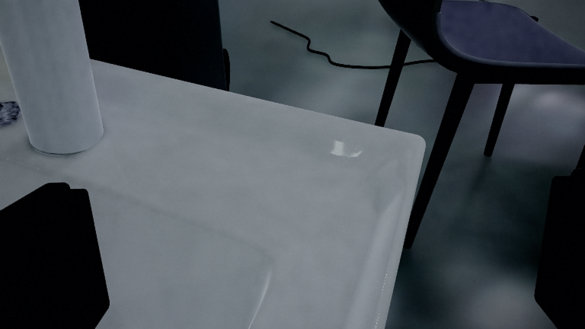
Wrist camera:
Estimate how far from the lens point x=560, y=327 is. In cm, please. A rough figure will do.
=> Around 7 centimeters.
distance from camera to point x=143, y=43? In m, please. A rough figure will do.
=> Close to 0.72 meters.
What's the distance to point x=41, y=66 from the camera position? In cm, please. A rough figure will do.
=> 29 centimeters.
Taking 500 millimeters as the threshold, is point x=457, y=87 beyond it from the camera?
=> yes
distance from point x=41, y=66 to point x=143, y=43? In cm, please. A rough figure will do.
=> I get 46 centimeters.
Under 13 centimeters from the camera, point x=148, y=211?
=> no
